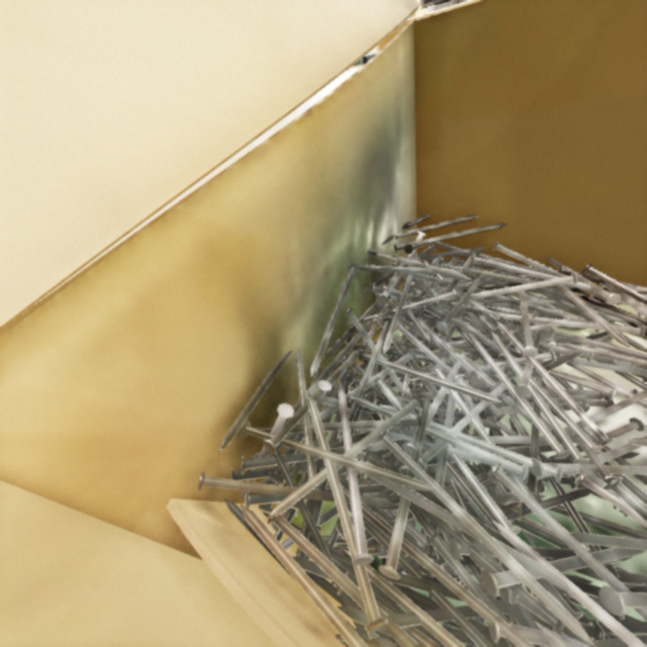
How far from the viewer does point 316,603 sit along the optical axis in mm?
91

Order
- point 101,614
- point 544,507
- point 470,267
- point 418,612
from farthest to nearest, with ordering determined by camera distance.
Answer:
1. point 470,267
2. point 544,507
3. point 418,612
4. point 101,614

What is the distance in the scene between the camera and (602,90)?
163mm

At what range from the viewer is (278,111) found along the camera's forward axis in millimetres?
112

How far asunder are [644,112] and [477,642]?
0.246 metres

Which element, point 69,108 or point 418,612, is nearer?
point 69,108

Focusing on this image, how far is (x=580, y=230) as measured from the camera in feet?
0.664

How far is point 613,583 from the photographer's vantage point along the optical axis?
93mm

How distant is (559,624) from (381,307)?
15.8cm

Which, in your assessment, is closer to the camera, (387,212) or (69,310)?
(69,310)

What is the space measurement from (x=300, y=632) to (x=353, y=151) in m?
0.190

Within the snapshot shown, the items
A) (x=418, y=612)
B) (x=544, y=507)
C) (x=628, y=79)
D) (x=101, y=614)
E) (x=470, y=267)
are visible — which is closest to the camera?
(x=101, y=614)

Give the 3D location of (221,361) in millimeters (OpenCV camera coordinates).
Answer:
(-39, 14, 119)

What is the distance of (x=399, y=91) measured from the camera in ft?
0.595

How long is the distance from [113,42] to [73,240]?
2.21 inches

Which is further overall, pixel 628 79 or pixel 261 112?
pixel 628 79

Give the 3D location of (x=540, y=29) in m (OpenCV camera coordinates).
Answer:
(0.110, -0.149, 0.159)

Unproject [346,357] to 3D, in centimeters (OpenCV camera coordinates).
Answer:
(1.2, 1.8, 16.8)

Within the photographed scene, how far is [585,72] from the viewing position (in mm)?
162

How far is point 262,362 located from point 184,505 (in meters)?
0.060

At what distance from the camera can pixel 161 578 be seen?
96 millimetres

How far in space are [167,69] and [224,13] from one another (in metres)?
0.036

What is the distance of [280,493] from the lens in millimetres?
114
